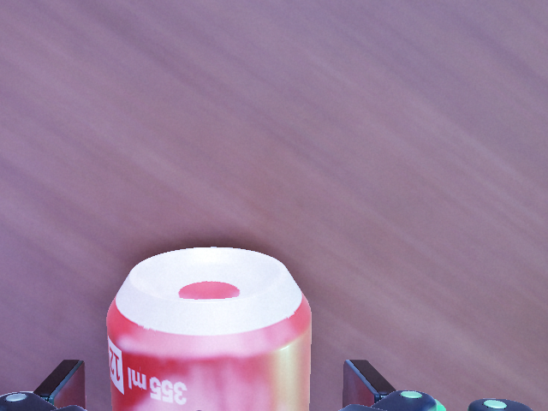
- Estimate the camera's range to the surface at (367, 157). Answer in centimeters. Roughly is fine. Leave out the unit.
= 20
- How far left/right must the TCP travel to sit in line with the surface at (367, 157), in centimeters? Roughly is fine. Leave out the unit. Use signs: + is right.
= 5
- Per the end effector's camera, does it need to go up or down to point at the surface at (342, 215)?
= up
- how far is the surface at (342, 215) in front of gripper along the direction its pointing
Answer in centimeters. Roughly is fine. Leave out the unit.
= 1
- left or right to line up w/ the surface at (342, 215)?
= right
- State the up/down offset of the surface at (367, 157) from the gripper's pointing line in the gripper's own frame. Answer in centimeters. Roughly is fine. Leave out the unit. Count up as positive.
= 8
